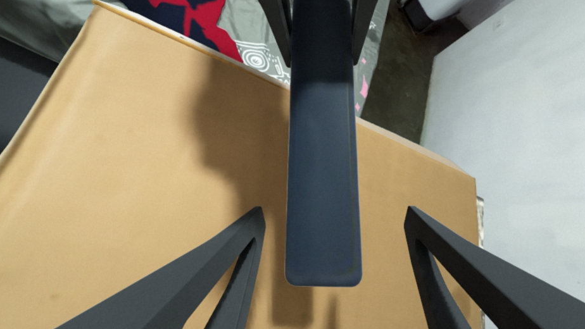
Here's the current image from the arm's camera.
Operator: how much to nudge the hand left or right for pixel x=310, y=152
In cm, please.
Robot: left 1.2 cm
Operator: How far forward is pixel x=310, y=152, measured from the fingertips along where the gripper points?
A) 9.7 cm
B) 21.3 cm
C) 4.4 cm
D) 2.0 cm
Robot: D
Operator: Is pixel x=343, y=1 left or right of the gripper, and by how much? In cm, please.
Robot: right 0.4 cm
Operator: Question for the scene: gripper goes 4 cm ahead in its facing direction — is pixel x=343, y=1 still beyond it?
A) No
B) Yes
Robot: B
